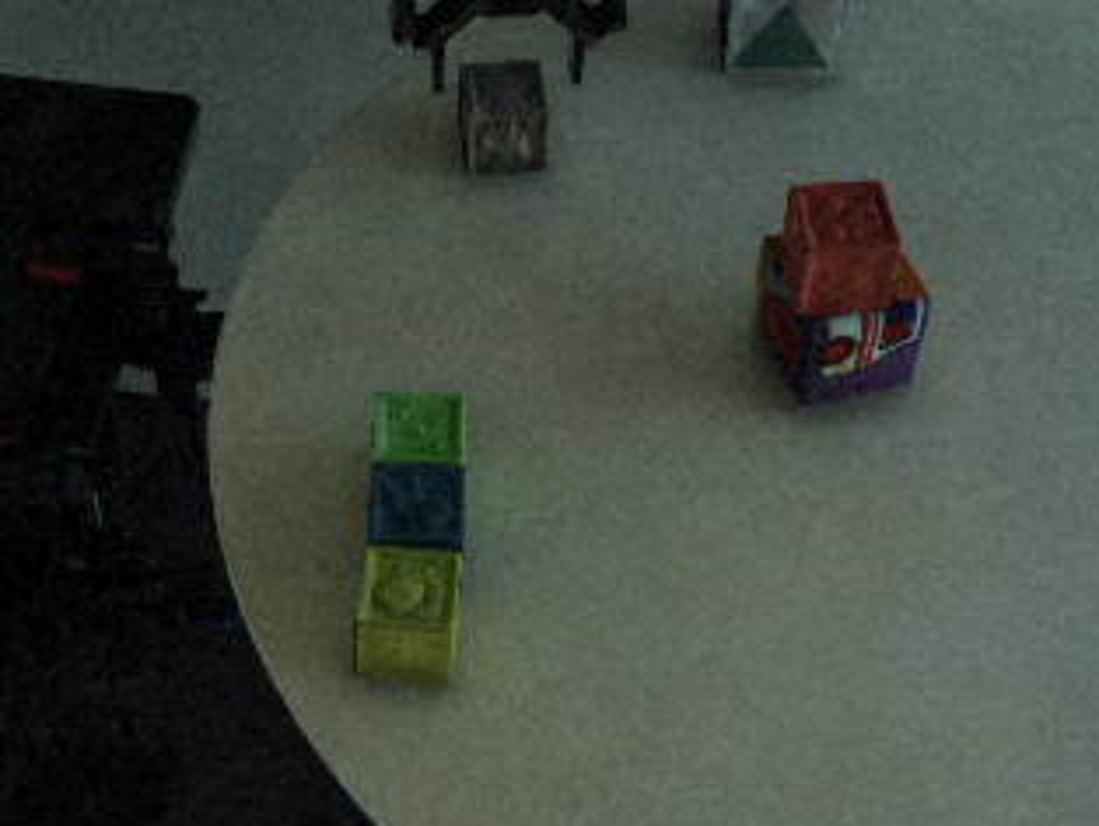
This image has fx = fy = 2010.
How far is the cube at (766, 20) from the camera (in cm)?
136.2
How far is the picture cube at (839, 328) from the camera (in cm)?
122.0
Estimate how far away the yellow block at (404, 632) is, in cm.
112.5
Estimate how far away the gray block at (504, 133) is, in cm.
134.0
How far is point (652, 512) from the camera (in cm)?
119.2
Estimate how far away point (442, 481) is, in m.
1.143
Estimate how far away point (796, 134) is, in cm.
139.1
